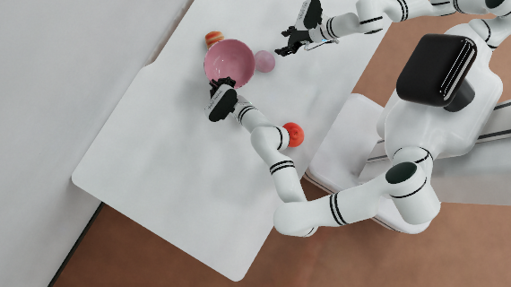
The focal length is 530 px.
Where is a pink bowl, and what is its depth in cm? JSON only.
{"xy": [243, 63], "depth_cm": 156.4}
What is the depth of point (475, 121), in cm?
113.1
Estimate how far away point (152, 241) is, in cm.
228.7
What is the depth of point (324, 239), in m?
2.333
